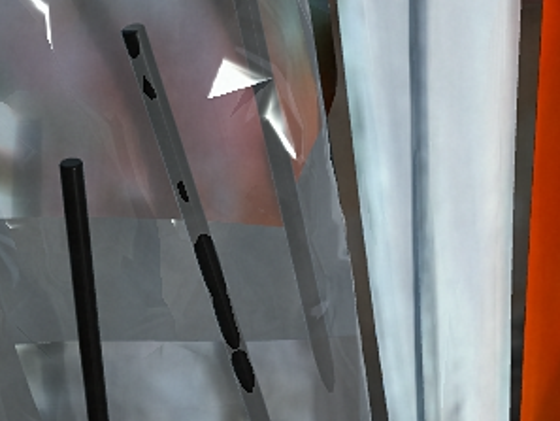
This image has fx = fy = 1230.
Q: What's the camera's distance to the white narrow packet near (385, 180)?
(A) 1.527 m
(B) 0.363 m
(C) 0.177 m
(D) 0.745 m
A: C
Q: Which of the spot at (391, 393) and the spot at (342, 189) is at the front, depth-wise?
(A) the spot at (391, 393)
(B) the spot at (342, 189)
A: A
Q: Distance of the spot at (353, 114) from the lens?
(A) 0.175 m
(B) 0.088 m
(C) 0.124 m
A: A
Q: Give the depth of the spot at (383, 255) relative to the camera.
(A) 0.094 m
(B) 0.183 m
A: B
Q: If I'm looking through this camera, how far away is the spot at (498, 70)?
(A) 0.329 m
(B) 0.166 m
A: B
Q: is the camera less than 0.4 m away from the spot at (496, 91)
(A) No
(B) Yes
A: B
